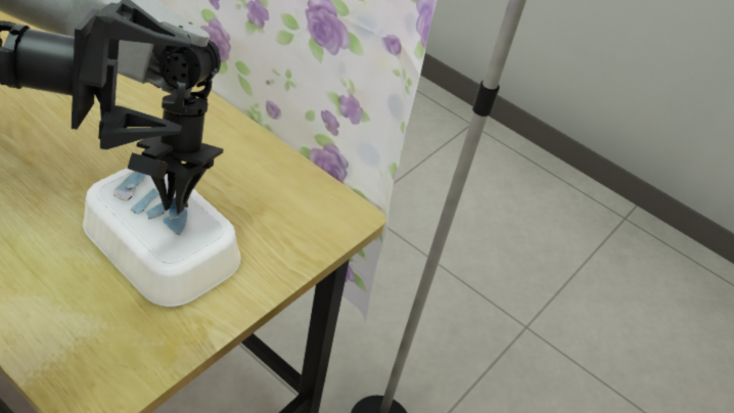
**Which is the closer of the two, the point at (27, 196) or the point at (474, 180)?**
The point at (27, 196) is closer to the camera.

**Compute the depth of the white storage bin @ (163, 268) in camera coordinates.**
Depth: 109.0 centimetres.

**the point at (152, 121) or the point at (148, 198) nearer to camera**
That would be the point at (152, 121).

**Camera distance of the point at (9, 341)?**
Looks like 104.8 centimetres.

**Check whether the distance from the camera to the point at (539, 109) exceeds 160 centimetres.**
yes

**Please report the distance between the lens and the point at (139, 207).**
Close to 115.6 centimetres.

